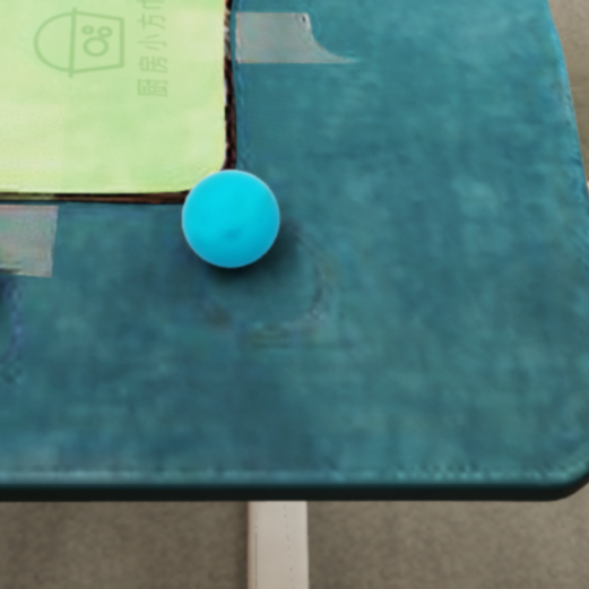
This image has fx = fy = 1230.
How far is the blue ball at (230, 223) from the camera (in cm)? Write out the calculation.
Real size ~ 6.3 cm
Endpoints: (230, 169), (230, 267)
Size in the image = 267 - 169 = 98 px
Distance = focal length * real size / size in the image = 1230 * 6.3 / 98 = 79.1 cm
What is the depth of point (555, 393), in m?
0.783
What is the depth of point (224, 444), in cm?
74.8
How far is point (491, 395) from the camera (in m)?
0.780
